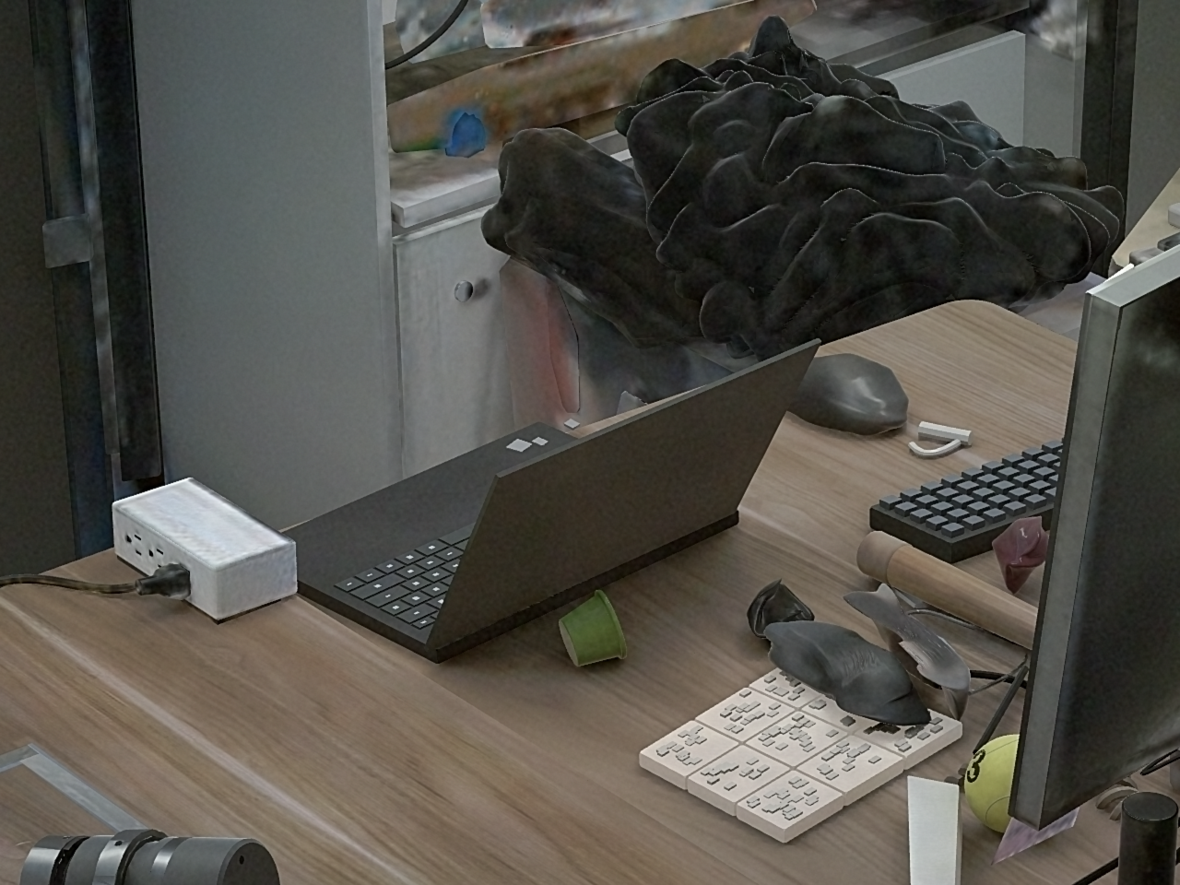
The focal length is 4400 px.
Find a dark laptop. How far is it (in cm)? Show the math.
Position in the image: (619, 483)
Edges: (331, 610), (784, 415)
Size in the image = √((784 − 331)² + (610 − 415)²) = 493 px
Real size ≈ 36.6 cm
Distance from the camera = focal length × real size / size in the image = 4400 × 36.6 / 493 = 326.7 cm
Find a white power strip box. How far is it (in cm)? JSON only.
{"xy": [235, 551], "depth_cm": 316.8}
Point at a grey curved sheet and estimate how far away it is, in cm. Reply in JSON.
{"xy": [933, 664], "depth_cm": 308.2}
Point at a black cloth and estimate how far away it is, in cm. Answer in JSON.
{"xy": [899, 231], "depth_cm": 394.3}
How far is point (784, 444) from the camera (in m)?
3.502
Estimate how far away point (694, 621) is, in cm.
324.5
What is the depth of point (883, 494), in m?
3.420
